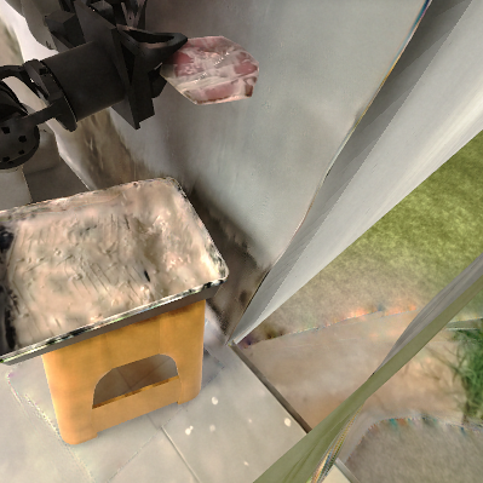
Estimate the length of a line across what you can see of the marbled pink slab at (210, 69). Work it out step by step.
Actual span ≈ 10.3 cm
Opposite edges: (161, 75), (258, 65)
Apparent span = √((258 - 161)² + (75 - 65)²) = 98 px
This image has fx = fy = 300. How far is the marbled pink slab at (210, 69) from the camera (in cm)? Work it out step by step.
Depth = focal length · actual span / apparent span = 300 · 10.3 / 98 = 31.5 cm
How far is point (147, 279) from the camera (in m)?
0.535
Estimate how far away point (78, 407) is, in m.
0.595
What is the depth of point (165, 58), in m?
0.314
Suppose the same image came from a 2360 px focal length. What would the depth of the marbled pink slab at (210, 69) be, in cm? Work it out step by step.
Depth = focal length · actual span / apparent span = 2360 · 10.3 / 98 = 248.0 cm
